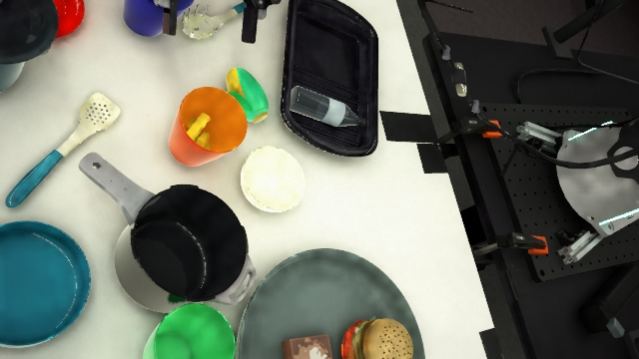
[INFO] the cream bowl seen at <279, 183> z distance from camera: 77 cm.
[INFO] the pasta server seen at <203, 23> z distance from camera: 80 cm.
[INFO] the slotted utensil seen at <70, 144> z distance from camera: 64 cm.
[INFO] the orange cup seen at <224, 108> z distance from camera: 70 cm.
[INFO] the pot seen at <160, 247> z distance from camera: 66 cm.
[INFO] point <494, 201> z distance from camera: 96 cm.
